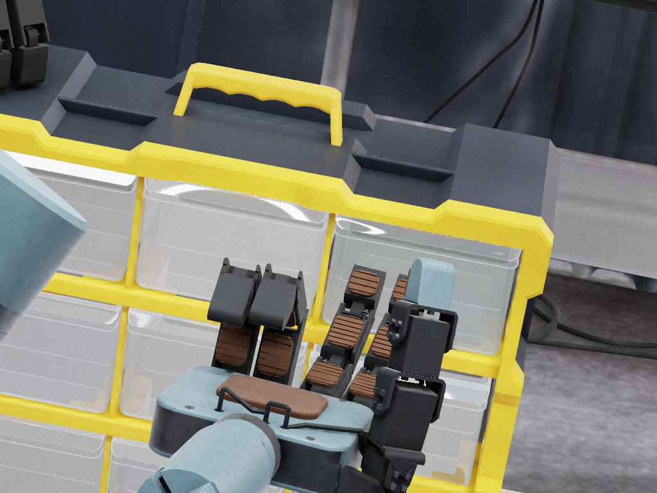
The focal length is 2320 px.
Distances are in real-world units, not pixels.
The direct distance between the point at (x=87, y=429) and the point at (x=149, y=162) works out to twenty centimetres.
The depth of the point at (x=641, y=439) exceeds that of the point at (x=149, y=162) by one hundred seventy-five centimetres.
Depth comparison of the point at (x=643, y=180) and the point at (x=87, y=429): the farther is the point at (x=643, y=180).
Along the camera's viewing axis, the point at (x=111, y=33) is three hundred twenty-two centimetres out.
Of the point at (x=647, y=190) and the point at (x=474, y=190), the one with the larger depth is the point at (x=647, y=190).
The actual distance between the point at (x=111, y=33) and the point at (x=474, y=190) is close to one hundred eighty-four centimetres.
